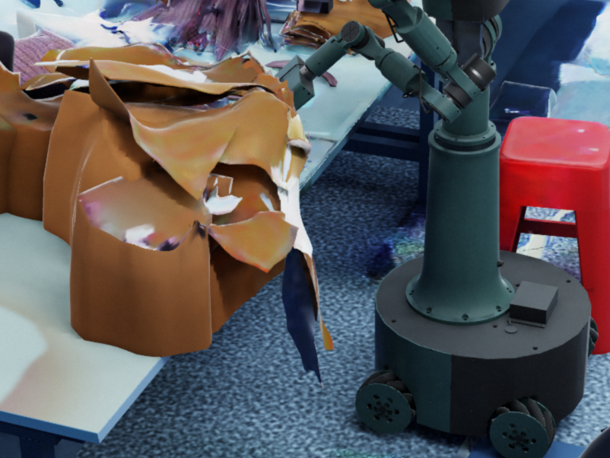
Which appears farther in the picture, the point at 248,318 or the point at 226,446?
the point at 248,318

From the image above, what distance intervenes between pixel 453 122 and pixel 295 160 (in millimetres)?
632

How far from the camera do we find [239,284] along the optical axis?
3166mm

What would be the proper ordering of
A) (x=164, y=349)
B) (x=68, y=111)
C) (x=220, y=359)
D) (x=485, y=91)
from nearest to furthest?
(x=164, y=349) → (x=68, y=111) → (x=485, y=91) → (x=220, y=359)

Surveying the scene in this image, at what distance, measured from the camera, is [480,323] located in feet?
13.080

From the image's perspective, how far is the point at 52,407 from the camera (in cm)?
292.1

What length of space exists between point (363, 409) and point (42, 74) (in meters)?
1.095

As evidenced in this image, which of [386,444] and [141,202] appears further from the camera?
[386,444]

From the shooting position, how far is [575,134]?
14.191 ft

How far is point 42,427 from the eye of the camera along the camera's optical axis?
2.897 meters

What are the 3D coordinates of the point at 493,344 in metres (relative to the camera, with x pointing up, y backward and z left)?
(-0.254, -3.917, -0.414)

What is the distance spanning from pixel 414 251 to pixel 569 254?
0.416 m

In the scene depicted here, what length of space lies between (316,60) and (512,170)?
714mm

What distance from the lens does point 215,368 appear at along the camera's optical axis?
4331 millimetres

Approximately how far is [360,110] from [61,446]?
103.7cm

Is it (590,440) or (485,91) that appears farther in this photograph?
(590,440)

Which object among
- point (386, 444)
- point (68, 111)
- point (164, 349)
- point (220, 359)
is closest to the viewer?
point (164, 349)

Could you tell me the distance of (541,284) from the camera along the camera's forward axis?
4.057 meters

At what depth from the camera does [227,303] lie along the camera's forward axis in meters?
3.137

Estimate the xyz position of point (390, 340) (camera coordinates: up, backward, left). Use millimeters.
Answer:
(-251, -3995, -192)

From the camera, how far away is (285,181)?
3265 mm

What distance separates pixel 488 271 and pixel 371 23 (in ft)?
2.241

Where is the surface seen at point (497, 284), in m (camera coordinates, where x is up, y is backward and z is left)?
(-0.126, -4.025, -0.434)
